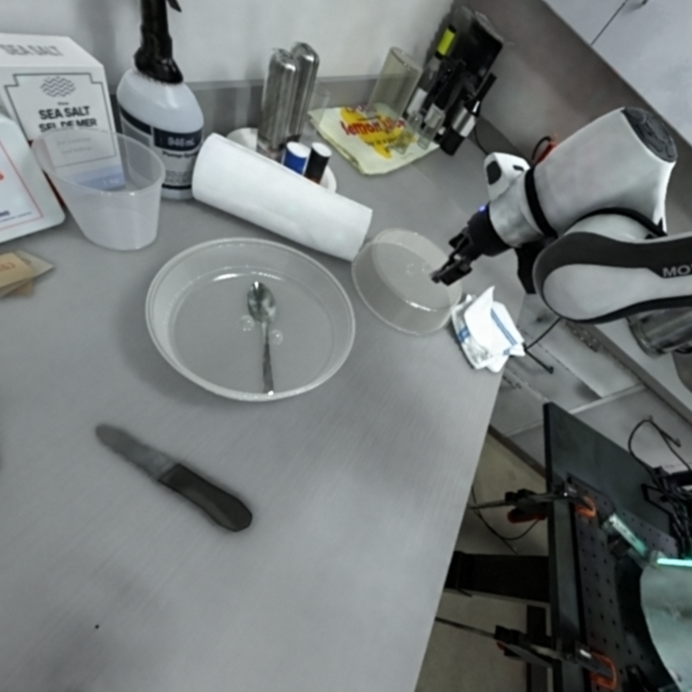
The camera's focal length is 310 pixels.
Which lies at the greater depth: pixel (526,397) or pixel (50,201)?
pixel (526,397)

Which lies at the greater depth: the sea salt box seen at (21,78) or the clear plastic cup seen at (114,168)?
the clear plastic cup

Which lies at the greater depth: pixel (617,24) or the clear plastic bowl seen at (221,339)?
pixel (617,24)

Which lies at the greater depth: pixel (283,83) or pixel (474,128)?
pixel (474,128)

Which lies at the greater depth: pixel (487,345) or pixel (127,65)?
pixel (487,345)

How far would I have to move to get from the sea salt box seen at (21,78) to the clear plastic cup seen at (114,168) in a straight line (m)?
0.111 metres

How long would a straight line from pixel (127,65) to the clear plastic bowl seen at (221,339) be (m)?
0.416 metres

